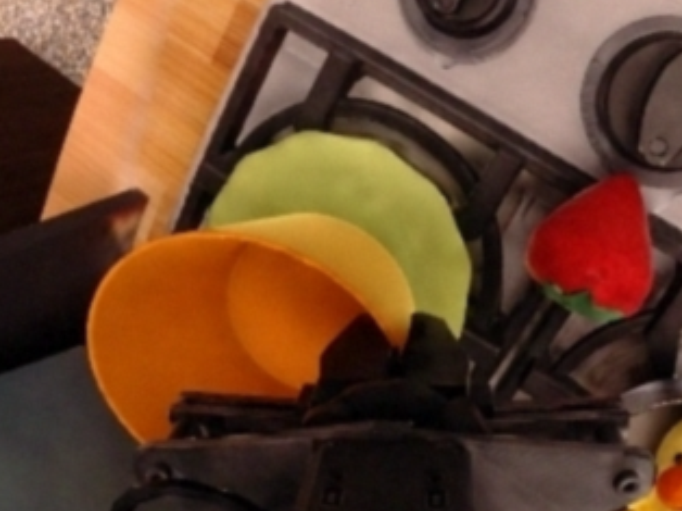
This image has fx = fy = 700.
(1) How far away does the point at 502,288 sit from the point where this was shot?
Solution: 24.7cm
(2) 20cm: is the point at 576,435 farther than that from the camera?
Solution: no
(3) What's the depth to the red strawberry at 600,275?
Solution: 18.5cm
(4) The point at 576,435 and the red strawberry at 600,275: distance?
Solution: 6.2cm
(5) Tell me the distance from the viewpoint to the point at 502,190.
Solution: 21.7cm
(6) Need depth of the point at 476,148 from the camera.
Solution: 23.5cm
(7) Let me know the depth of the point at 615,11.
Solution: 20.6cm
